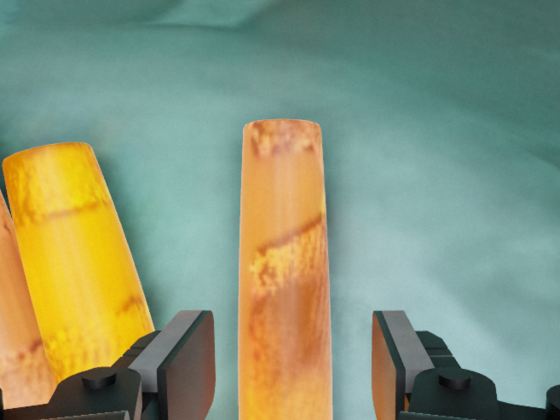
**Question:** Can you tell if the wooden handle at pixel (288,410) is more than 8 centimetres away from the camera? (Y/N)
**Answer:** Y

**Question:** So how far away from us is the surface at (75,240) in this picture? A rough figure will do.
**Answer:** It's roughly 16 centimetres from the lens.

**Question:** Taking 10 centimetres as the threshold, is the surface at (322,103) beyond it from the camera? (Y/N)
**Answer:** Y

**Question:** am i right that the surface at (66,413) is further from camera than the surface at (103,209)
(Y/N)
**Answer:** N

**Question:** How big is the depth gap between the surface at (500,191) and the surface at (505,412)? A rough figure will do.
**Answer:** by 9 centimetres

**Question:** How far is the surface at (324,212) from where the picture was taken? A rough figure will do.
**Answer:** Close to 16 centimetres.

